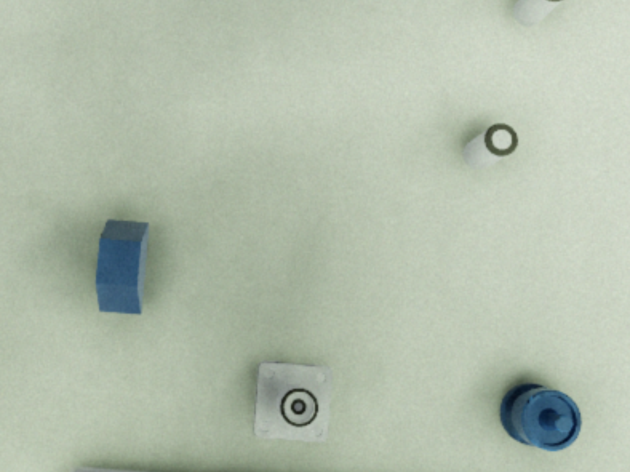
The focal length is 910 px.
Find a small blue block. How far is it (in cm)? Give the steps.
Location: (120, 253)
Edges: (117, 313), (125, 221)
Size in the image = √((125 - 117)² + (313 - 221)²) = 92 px
Actual size ≈ 2.1 cm
Depth = focal length × actual size / size in the image = 910 × 2.1 / 92 = 20.8 cm
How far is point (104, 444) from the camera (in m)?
0.216
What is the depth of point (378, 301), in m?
0.223
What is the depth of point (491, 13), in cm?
23.3
